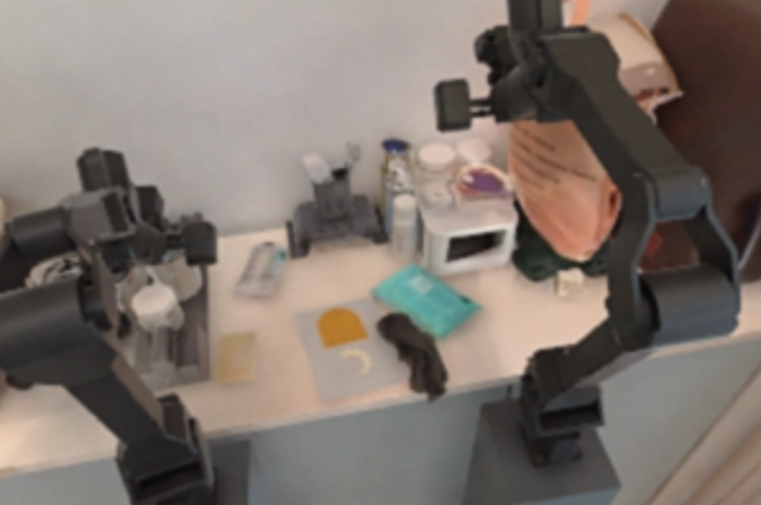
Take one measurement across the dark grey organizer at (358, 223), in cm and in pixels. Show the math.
Actual size ≈ 14.8 cm
Edge pixels: (291, 218), (372, 204)
Apparent size = √((372 - 291)² + (218 - 204)²) = 82 px
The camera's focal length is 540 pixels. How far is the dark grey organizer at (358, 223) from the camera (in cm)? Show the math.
Depth = focal length · actual size / apparent size = 540 · 14.8 / 82 = 97.5 cm
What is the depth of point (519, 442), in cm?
70.8
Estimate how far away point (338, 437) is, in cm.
82.9
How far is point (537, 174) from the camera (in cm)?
84.6
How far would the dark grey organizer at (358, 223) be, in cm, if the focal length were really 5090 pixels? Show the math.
Depth = focal length · actual size / apparent size = 5090 · 14.8 / 82 = 918.7 cm
